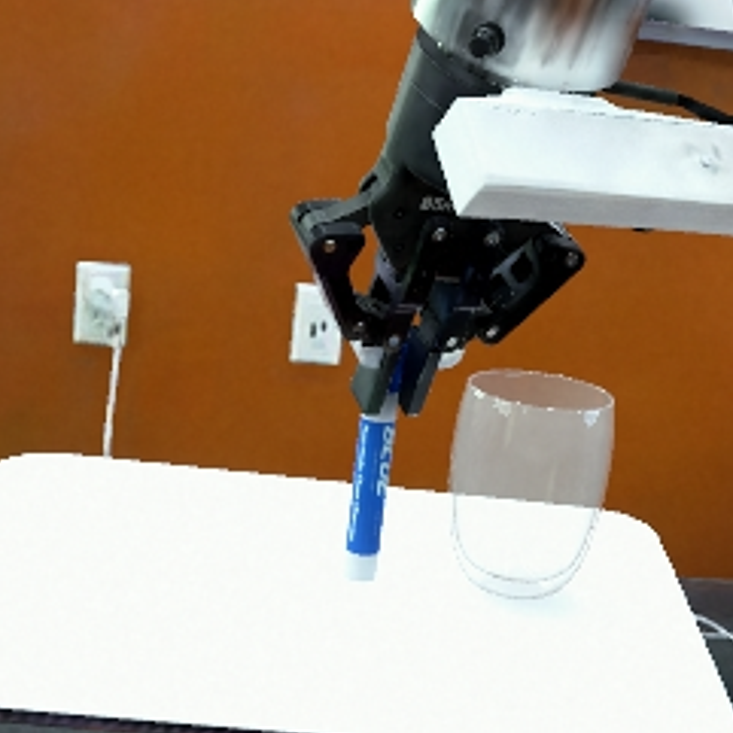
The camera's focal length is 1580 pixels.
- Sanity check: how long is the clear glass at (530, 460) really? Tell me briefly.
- Maybe 0.132 m.
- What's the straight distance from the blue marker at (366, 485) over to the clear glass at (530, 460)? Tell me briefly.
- Approximately 0.130 m.
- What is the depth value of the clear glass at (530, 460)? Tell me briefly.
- Close to 0.829 m.
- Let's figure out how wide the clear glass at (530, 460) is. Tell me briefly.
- 0.084 m wide.
